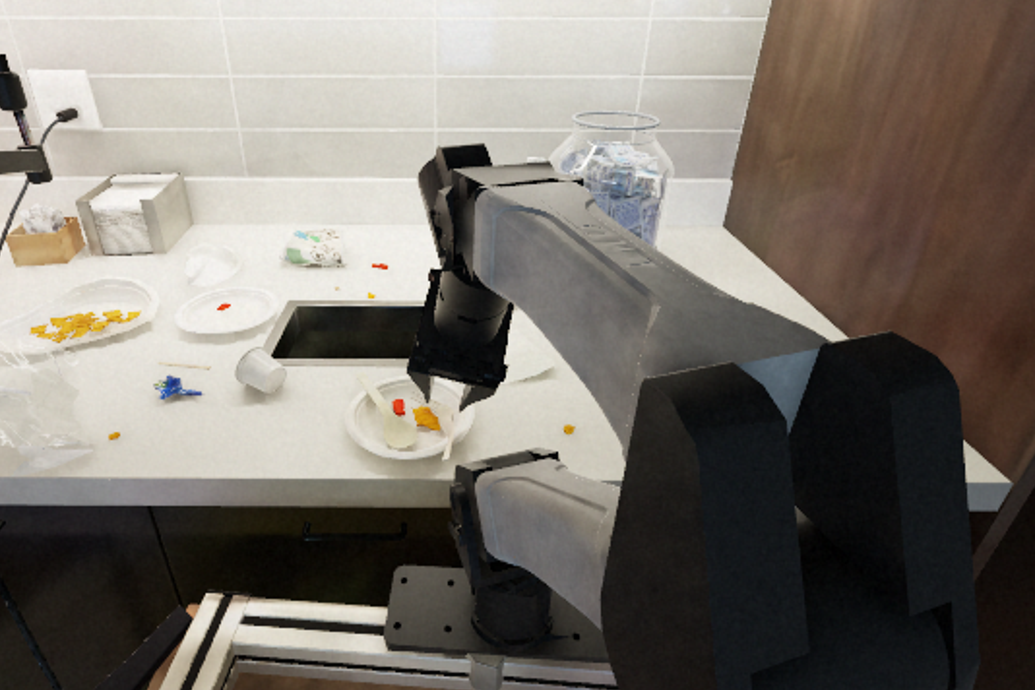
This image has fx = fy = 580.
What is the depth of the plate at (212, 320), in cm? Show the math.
Actual size ≈ 15.3 cm
Edge pixels: (178, 310), (279, 310)
Size in the image = 279 - 178 = 101 px
Depth = focal length × actual size / size in the image = 580 × 15.3 / 101 = 87.9 cm
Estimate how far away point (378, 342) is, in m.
1.321
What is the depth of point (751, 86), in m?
1.145
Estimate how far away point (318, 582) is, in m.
0.713
